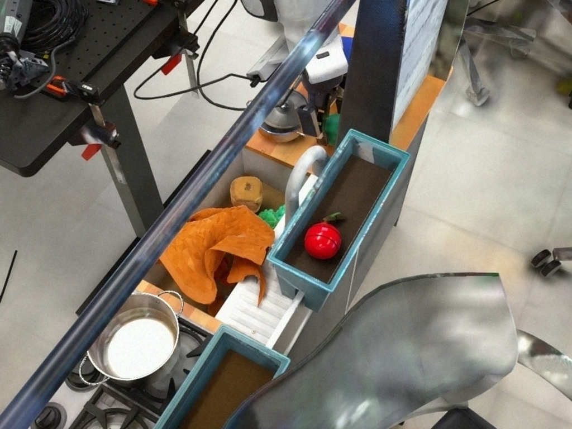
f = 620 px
distance the spot at pixel [67, 135] and the teal planter box located at [378, 166]
Answer in inches.
=> 20.2
distance the spot at pixel [61, 358] and the silver pot located at [142, 362]
Answer in inches.
=> 19.8
distance the yellow-brown toy food located at [248, 195] and the office chair located at [553, 267]
Answer in inches.
=> 36.0
distance the orange towel located at [204, 232] and the shiny red ball located at [325, 247]
Answer in inches.
=> 9.9
distance the spot at pixel [21, 257] and the spot at pixel [152, 20]
Answer in inches.
=> 33.7
distance the spot at pixel [282, 136] and the spot at pixel [317, 109]
Answer in inches.
=> 4.6
